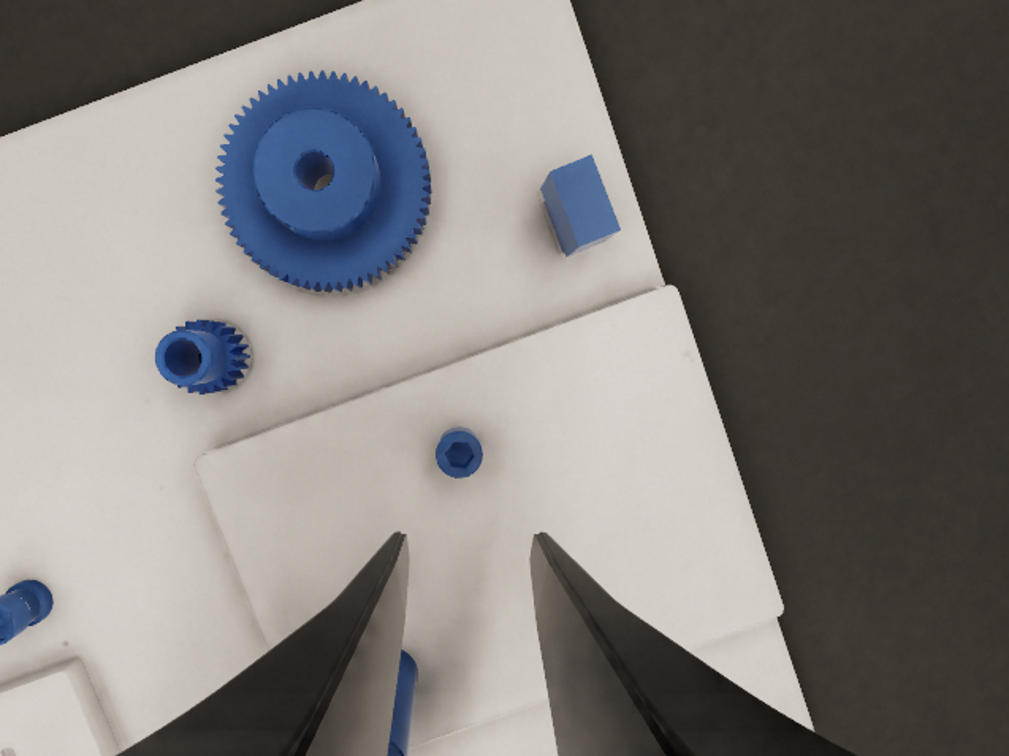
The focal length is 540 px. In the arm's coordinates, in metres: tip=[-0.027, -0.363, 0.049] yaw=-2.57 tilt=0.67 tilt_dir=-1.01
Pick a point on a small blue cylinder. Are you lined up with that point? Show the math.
Small blue cylinder: pixel (456, 447)
Going straight down, the gripper lands at: (466, 493)
Error right in the image ≈ -0.003 m
Error up in the image ≈ 0.016 m
Image right, in the arm's axes = (cos(yaw), sin(yaw)) = (cos(-2.57), sin(-2.57)) = (-0.841, -0.541)
Image up, in the arm's axes = (-sin(yaw), cos(yaw)) = (0.541, -0.841)
Move = error right × image right + error up × image up = -0.003 × (-0.841, -0.541) + 0.016 × (0.541, -0.841) = (0.011, -0.012) m
Target = tip + move = (-0.027, -0.363) + (0.011, -0.012) = (-0.016, -0.375) m
Length of the move = √(0.011² + (-0.012)²) = 0.016 m
Lined up (within 0.02 m)? 0.016 < 0.02, so yes
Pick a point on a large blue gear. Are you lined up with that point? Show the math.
Large blue gear: pixel (273, 156)
Going straight down, the gripper lands at: (466, 493)
Error right in the image ≈ -0.053 m
Error up in the image ≈ 0.095 m
Image right, in the arm's axes = (cos(yaw), sin(yaw)) = (cos(-2.57), sin(-2.57)) = (-0.841, -0.541)
Image up, in the arm's axes = (-sin(yaw), cos(yaw)) = (0.541, -0.841)
Move = error right × image right + error up × image up = -0.053 × (-0.841, -0.541) + 0.095 × (0.541, -0.841) = (0.096, -0.051) m
Target = tip + move = (-0.027, -0.363) + (0.096, -0.051) = (0.069, -0.414) m
Length of the move = √(0.096² + (-0.051)²) = 0.109 m
Lined up (within 0.02 m)? 0.109 ≥ 0.02, so no
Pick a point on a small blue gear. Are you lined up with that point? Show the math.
Small blue gear: pixel (179, 358)
Going straight down, the gripper lands at: (466, 493)
Error right in the image ≈ -0.084 m
Error up in the image ≈ 0.040 m
Image right, in the arm's axes = (cos(yaw), sin(yaw)) = (cos(-2.57), sin(-2.57)) = (-0.841, -0.541)
Image up, in the arm's axes = (-sin(yaw), cos(yaw)) = (0.541, -0.841)
Move = error right × image right + error up × image up = -0.084 × (-0.841, -0.541) + 0.040 × (0.541, -0.841) = (0.092, 0.012) m
Target = tip + move = (-0.027, -0.363) + (0.092, 0.012) = (0.065, -0.351) m
Length of the move = √(0.092² + 0.012²) = 0.093 m
Lined up (within 0.02 m)? 0.093 ≥ 0.02, so no
